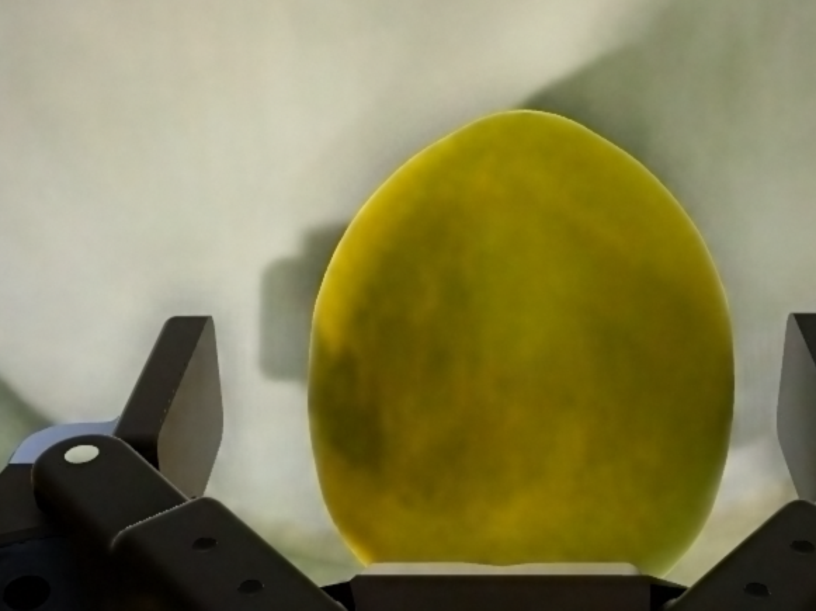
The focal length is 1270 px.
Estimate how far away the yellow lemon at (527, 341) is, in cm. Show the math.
True size: about 5.7 cm
Endpoints: (310, 333), (732, 349)
Size in pixels = sqrt((732 - 310)^2 + (349 - 333)^2) = 422 px
Depth = focal length * true size / size in pixels = 1270 * 5.7 / 422 = 17.2 cm
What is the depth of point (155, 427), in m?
0.161
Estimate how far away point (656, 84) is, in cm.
20.9
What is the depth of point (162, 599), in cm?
12.5
